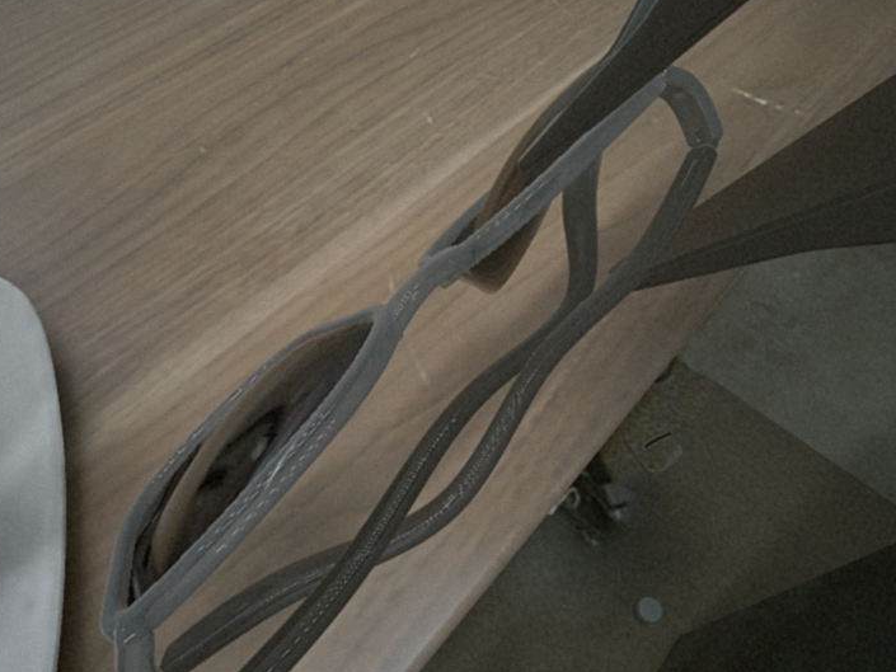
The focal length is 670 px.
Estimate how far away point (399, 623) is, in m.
0.17
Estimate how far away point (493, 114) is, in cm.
28.6
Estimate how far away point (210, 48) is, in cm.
30.1
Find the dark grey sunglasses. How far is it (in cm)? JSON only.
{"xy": [294, 412], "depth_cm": 9.5}
